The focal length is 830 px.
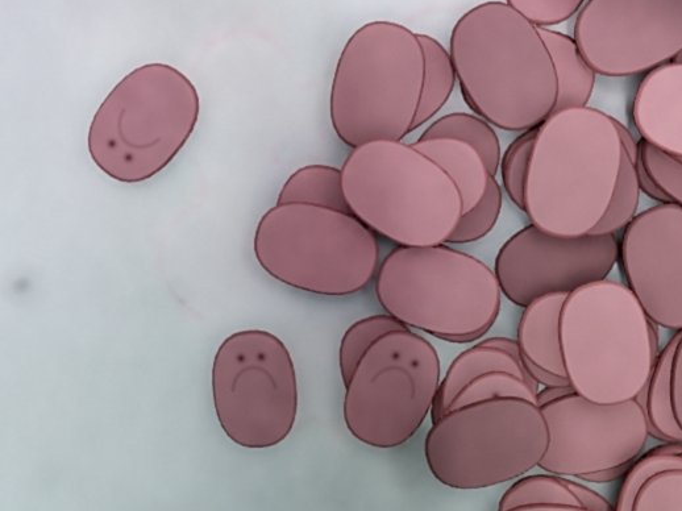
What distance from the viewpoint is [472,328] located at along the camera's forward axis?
23.4cm

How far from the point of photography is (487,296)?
23.2 centimetres

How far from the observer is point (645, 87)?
21.9cm

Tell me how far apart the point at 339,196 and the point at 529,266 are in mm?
57

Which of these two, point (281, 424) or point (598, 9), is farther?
point (281, 424)

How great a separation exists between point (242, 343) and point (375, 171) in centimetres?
6.3

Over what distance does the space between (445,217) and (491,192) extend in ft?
0.051

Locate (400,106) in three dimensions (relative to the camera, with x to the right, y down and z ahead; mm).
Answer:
(16, -41, 226)

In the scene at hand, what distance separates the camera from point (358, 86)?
22.6cm

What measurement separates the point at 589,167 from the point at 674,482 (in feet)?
0.293

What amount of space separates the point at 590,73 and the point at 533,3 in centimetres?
2.4

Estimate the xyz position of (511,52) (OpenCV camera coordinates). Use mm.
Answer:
(46, -54, 221)

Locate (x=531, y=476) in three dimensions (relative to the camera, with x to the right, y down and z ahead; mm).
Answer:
(55, 64, 237)

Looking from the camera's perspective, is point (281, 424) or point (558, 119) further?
point (281, 424)

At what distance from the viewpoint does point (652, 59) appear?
0.218m

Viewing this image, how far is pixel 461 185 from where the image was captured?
0.226 meters

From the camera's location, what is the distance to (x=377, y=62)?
8.87 inches

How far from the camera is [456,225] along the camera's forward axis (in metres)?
0.225

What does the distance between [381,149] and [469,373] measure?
67mm

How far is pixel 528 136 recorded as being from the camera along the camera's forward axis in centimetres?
22.9
